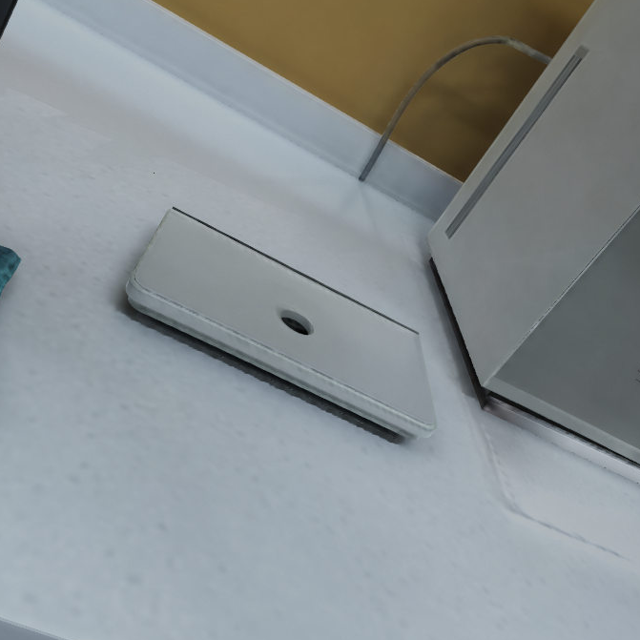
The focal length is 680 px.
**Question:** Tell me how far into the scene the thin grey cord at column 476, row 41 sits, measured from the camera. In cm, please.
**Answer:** Roughly 63.7 cm.

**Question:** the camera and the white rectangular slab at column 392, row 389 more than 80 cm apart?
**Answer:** Nope.

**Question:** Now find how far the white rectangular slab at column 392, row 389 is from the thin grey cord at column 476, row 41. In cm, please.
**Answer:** Roughly 41.4 cm.

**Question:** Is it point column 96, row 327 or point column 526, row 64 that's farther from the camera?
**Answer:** Point column 526, row 64.

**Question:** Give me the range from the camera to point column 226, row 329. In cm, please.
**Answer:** Roughly 33.6 cm.

